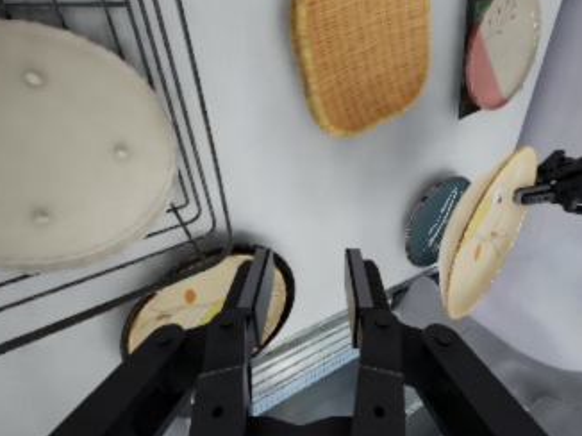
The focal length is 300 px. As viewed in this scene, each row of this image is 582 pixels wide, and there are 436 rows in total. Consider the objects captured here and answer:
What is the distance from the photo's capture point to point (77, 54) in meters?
0.225

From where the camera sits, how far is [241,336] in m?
0.103

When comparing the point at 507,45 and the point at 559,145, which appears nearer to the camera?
the point at 507,45

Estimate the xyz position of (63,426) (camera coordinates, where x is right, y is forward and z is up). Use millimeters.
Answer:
(-54, 86, -49)

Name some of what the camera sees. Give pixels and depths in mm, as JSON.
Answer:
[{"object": "dark round plate", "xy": [288, 281], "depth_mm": 471}, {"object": "square wicker plate", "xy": [374, 29], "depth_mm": 338}, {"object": "cream bird plate", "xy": [495, 220], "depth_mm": 351}]

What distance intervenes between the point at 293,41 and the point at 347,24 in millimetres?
77

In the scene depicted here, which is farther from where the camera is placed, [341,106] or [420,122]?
[420,122]

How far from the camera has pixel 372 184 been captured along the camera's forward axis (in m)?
0.499

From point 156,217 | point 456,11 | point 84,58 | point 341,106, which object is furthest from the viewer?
point 456,11

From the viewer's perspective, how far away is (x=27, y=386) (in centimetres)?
39.0

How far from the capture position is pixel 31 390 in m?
0.394

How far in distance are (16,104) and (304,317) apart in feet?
1.606

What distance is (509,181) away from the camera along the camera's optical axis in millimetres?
321

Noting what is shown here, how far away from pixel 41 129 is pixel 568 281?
39.65 inches

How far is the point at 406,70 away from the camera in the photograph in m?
0.383

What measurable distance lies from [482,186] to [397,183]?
0.291m

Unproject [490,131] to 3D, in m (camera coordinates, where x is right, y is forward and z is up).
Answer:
(0.453, 0.596, 0.201)

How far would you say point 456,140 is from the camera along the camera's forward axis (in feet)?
1.815
